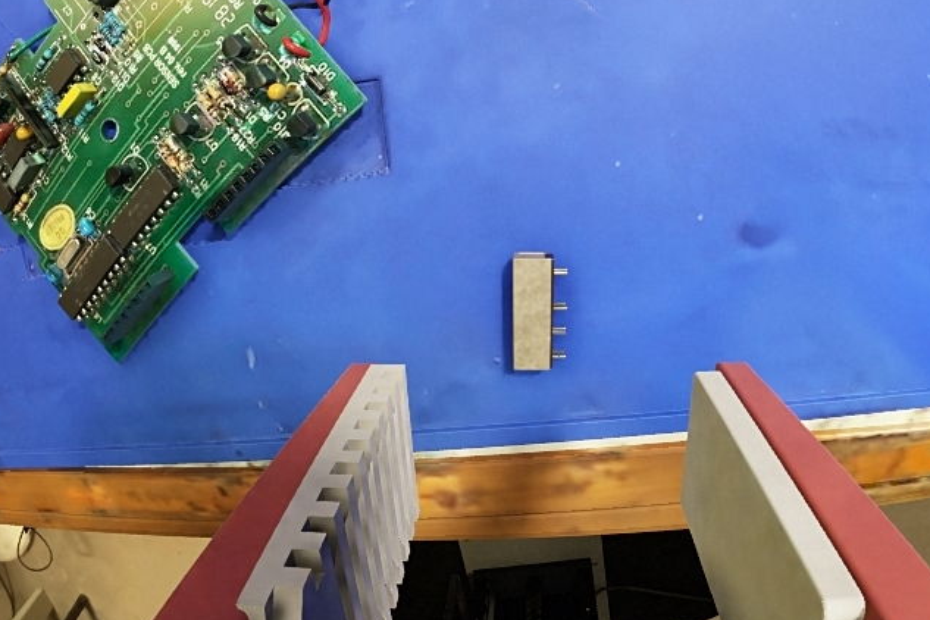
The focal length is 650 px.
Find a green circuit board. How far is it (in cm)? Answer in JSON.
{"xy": [143, 33], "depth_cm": 10.2}
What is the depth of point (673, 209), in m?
0.125
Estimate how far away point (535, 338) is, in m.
0.127
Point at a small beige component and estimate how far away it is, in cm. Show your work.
Pixel: (531, 353)
Edges: (539, 253), (539, 370)
Span in pixels = 370 - 253 = 117 px
Real span ≈ 2.3 cm
Depth = focal length × real span / span in pixels = 650 × 2.3 / 117 = 12.8 cm
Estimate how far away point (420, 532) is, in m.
0.153
